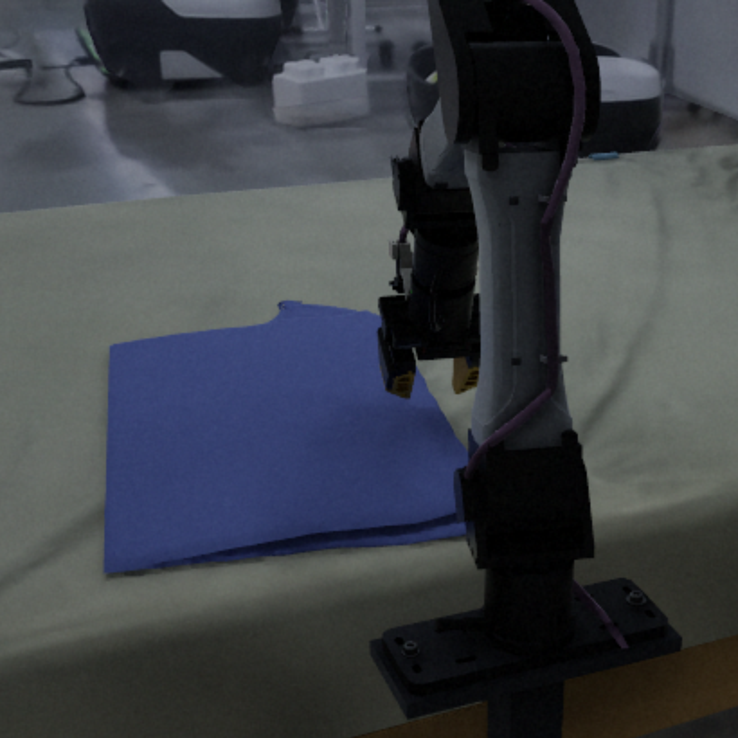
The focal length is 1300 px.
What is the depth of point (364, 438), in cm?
119.9
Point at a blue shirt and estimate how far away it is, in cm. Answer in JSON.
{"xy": [274, 470], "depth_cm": 113.8}
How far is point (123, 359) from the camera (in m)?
1.380
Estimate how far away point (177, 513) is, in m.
1.076
